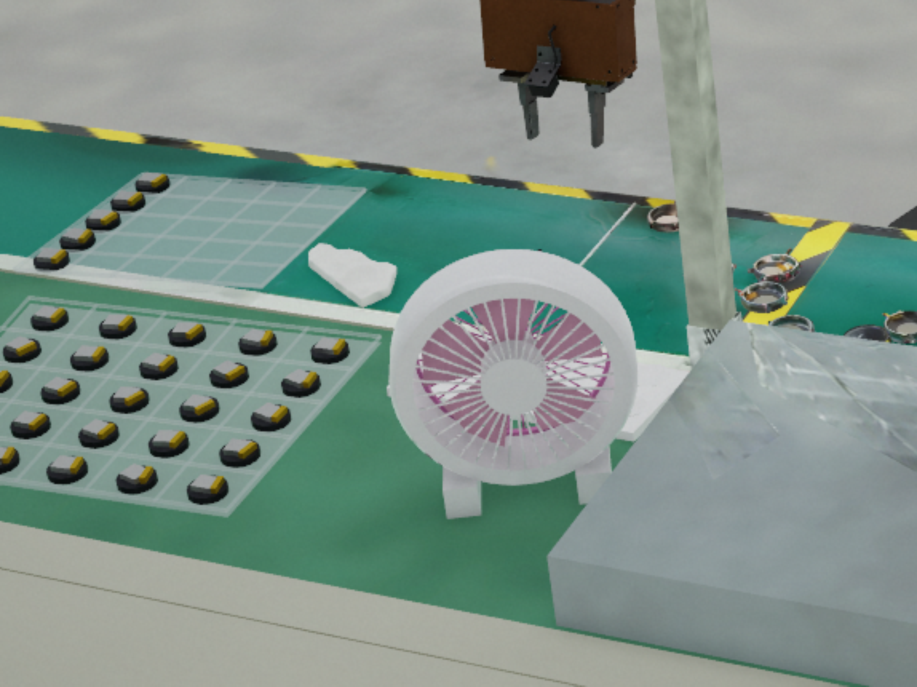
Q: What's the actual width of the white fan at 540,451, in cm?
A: About 23 centimeters
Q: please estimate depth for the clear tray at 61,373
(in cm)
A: About 302 centimeters
